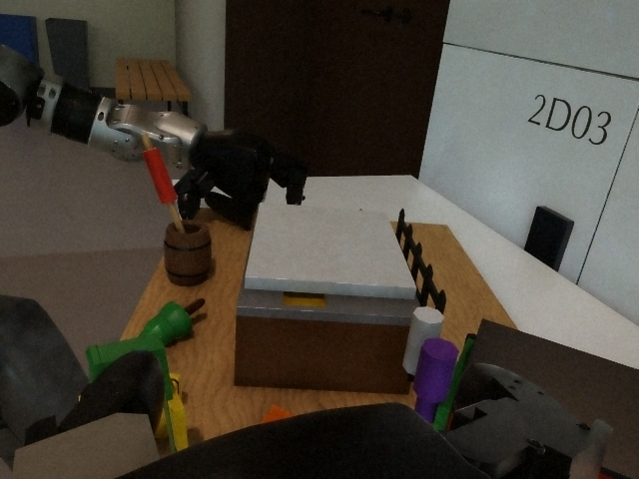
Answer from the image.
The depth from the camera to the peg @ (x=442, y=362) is eight inches.
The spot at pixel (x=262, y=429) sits three inches from the camera.
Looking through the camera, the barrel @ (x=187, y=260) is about eighteen inches away.
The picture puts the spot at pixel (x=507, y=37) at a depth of twenty-seven inches.
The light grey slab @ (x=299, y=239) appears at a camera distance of sixteen inches.
